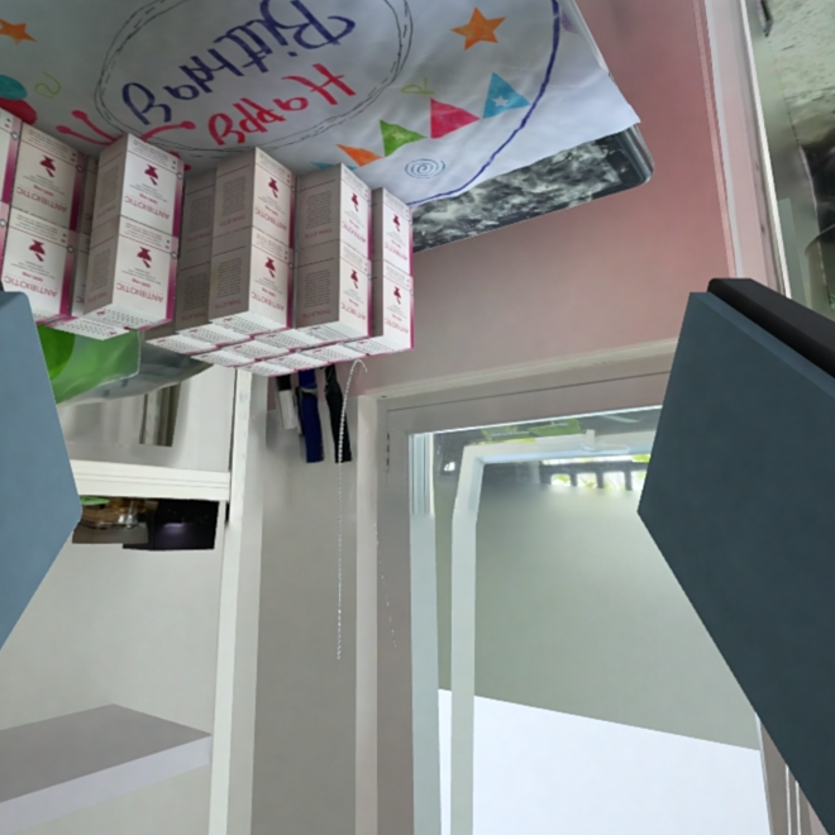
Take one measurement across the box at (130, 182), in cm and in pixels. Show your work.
Real span ≈ 8.7 cm
Endpoints: (97, 180), (182, 187)
Apparent span = sqrt((182 - 97)^2 + (187 - 180)^2) = 85 px
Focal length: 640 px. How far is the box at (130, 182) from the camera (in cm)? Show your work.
Distance from the camera = focal length * real span / apparent span = 640 * 8.7 / 85 = 65.5 cm
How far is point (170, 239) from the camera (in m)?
0.688
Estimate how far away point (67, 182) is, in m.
0.681
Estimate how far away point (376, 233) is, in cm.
76.3
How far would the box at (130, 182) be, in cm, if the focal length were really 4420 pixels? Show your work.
Distance from the camera = focal length * real span / apparent span = 4420 * 8.7 / 85 = 452.4 cm
